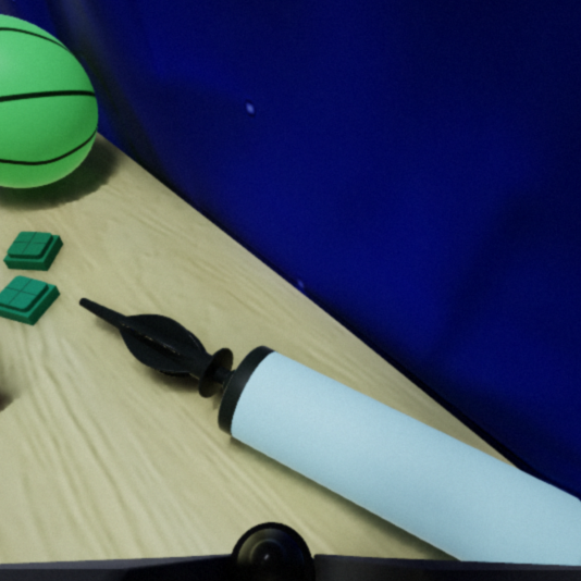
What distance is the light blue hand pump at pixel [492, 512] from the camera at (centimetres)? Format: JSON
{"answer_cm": 19.1}
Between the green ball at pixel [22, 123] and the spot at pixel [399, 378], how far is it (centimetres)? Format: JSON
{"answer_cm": 32.9}
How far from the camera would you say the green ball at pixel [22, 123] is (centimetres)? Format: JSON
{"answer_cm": 34.2}
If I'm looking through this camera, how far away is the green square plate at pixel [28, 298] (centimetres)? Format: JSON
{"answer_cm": 31.1}
